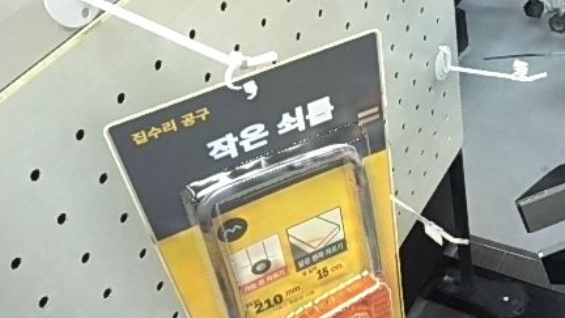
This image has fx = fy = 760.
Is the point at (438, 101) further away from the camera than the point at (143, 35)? yes
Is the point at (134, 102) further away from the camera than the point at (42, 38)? yes
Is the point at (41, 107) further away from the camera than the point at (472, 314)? no
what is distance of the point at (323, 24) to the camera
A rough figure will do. around 53 cm
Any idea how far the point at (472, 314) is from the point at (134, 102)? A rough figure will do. around 70 cm
